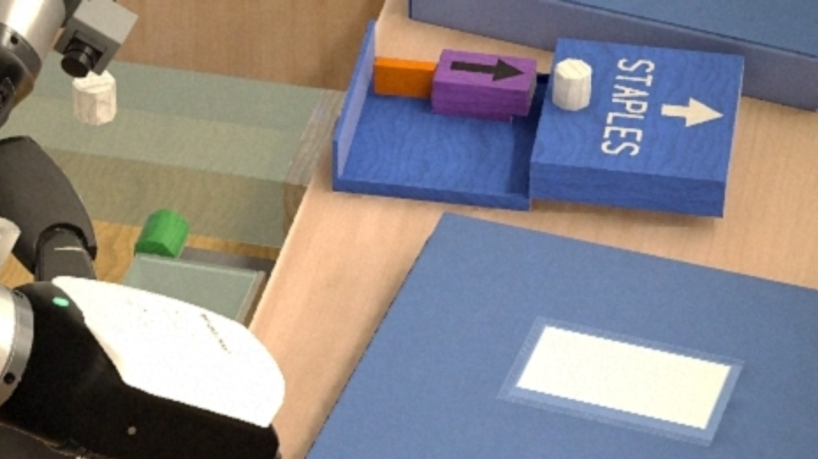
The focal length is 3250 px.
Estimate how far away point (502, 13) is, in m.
1.74
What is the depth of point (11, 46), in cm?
150.5
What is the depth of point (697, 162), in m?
1.60
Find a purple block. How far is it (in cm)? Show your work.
Location: (481, 83)
Endpoints: (432, 81), (534, 92)
Apparent span = √((534 - 432)² + (92 - 81)²) = 103 px
Real span ≈ 5.3 cm
Distance from the camera = focal length · real span / apparent span = 3250 · 5.3 / 103 = 167.2 cm
